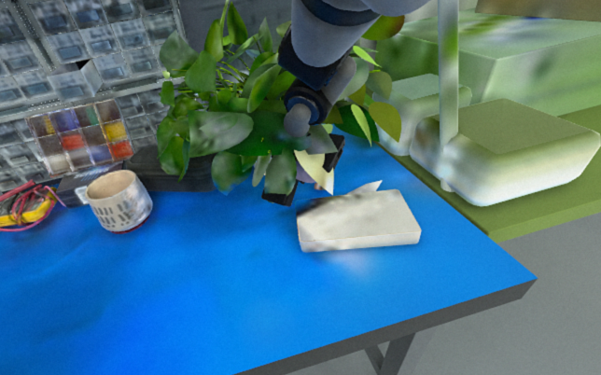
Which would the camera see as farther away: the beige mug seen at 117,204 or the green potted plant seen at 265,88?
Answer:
The beige mug, I'd say.
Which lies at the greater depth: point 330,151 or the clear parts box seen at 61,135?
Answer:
That's the clear parts box seen at 61,135.
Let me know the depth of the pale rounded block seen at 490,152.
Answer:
Roughly 52.8 cm.
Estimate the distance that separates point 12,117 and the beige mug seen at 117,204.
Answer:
Best guess: 35.6 cm.
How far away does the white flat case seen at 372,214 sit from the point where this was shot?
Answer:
About 49.0 cm.
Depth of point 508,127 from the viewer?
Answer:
Its depth is about 58.7 cm.
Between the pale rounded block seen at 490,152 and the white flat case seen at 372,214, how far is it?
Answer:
Best guess: 21.8 cm.
